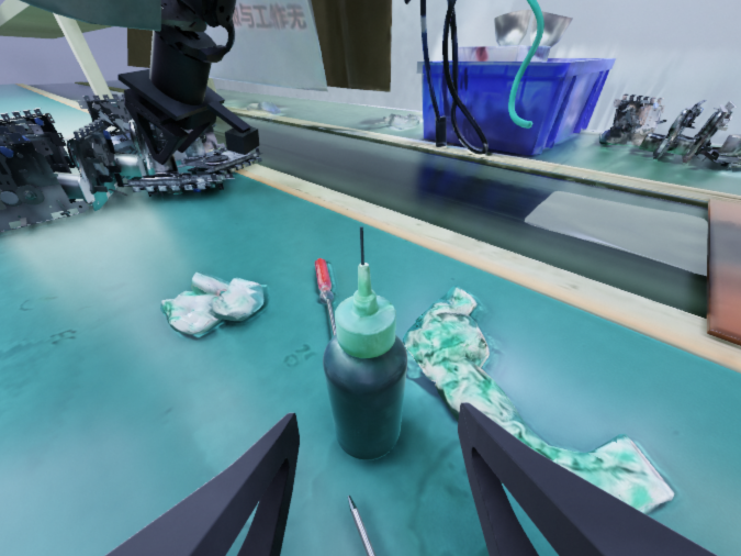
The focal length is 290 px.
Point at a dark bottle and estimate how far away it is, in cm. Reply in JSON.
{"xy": [356, 396], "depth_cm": 10.8}
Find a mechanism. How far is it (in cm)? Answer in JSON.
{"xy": [729, 151], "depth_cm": 51.6}
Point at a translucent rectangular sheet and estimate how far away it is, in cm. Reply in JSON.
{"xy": [624, 228], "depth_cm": 35.4}
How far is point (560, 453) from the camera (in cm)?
13.6
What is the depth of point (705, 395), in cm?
17.2
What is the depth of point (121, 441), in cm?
15.5
